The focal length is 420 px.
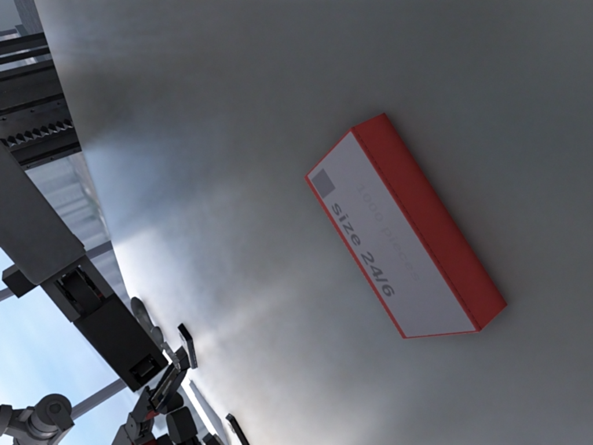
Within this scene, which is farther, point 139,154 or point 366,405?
point 139,154

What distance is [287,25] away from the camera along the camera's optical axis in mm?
150

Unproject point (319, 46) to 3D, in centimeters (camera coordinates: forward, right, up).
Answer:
(14.1, 0.8, 5.9)

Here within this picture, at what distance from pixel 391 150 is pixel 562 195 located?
0.153 feet

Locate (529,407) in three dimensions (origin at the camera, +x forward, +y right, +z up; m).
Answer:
(0.137, 0.076, -0.060)

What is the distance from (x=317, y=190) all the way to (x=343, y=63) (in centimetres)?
4.4

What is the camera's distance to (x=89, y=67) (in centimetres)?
40.3

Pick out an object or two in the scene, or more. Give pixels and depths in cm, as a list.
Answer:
- dark stapler (241, 438): 63.0 cm
- staple box (447, 295): 12.3 cm
- white paper sheets (212, 415): 82.3 cm

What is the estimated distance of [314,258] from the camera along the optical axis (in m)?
0.211

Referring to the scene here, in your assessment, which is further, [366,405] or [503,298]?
[366,405]

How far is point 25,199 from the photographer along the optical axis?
0.318 m

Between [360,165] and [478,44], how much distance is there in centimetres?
4.5

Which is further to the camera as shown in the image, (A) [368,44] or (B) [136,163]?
(B) [136,163]

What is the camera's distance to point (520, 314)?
124mm

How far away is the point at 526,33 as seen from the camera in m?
0.090

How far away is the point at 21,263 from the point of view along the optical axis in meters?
0.321

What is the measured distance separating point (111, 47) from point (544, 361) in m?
0.339

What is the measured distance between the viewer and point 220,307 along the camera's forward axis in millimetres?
409
